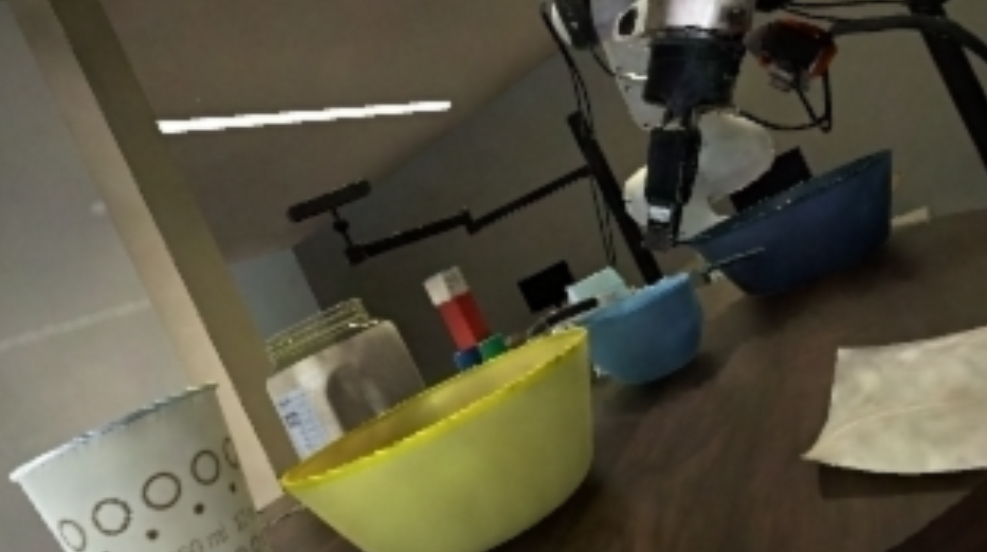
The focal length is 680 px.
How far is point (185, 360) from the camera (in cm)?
212.7
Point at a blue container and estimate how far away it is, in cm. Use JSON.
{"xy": [664, 312], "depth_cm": 44.3}
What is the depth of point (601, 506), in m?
0.295
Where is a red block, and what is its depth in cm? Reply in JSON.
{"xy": [461, 322], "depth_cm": 75.6}
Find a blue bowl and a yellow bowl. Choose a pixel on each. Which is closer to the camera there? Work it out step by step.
Blue bowl: pixel (852, 201), depth ≈ 51.0 cm
Yellow bowl: pixel (474, 455), depth ≈ 27.9 cm
Comparison: 27.9 < 51.0
Closer: yellow bowl
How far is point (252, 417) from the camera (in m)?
2.220
